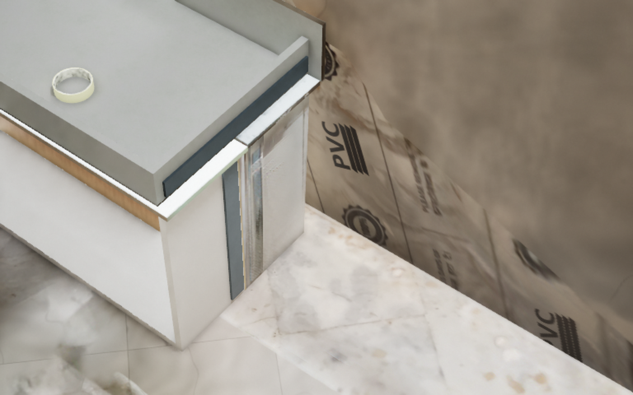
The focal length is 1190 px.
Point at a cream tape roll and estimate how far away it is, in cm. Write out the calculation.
Location: (65, 72)
Endpoints: (53, 88), (92, 82)
Size in pixels = √((92 - 53)² + (88 - 82)²) = 39 px
Actual size ≈ 8.1 cm
Depth = focal length · actual size / size in pixels = 1190 · 8.1 / 39 = 247.2 cm
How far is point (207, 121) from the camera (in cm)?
230.6
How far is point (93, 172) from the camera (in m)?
2.347
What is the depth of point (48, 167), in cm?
298.9
